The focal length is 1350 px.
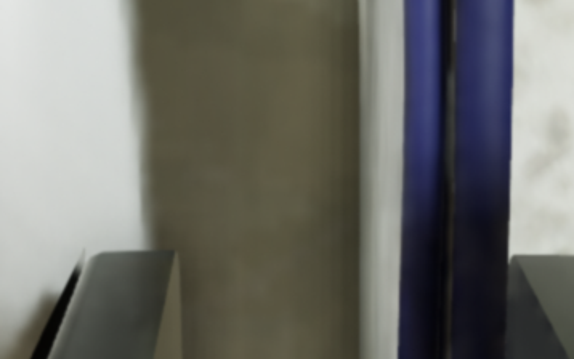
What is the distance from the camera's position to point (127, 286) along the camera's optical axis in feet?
0.274

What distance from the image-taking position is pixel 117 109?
10.7 cm

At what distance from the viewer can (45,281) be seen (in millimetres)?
109

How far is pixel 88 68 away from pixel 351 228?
0.089 feet

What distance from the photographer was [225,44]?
10.9 centimetres

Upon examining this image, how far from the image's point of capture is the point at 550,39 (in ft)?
0.398

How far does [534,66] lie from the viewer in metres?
0.121

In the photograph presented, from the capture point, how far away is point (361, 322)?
115 millimetres

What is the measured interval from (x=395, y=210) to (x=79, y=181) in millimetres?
46

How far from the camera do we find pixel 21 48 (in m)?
0.103

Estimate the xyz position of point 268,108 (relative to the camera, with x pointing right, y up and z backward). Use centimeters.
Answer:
(-0.2, 0.6, -11.1)

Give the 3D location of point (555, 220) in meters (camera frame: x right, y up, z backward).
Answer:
(0.025, -0.004, -0.126)

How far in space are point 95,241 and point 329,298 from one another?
2.2 cm

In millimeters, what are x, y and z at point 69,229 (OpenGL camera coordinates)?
(-17, -4, -108)

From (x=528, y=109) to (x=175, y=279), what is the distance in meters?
0.045

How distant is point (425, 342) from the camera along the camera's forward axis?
2.45 inches
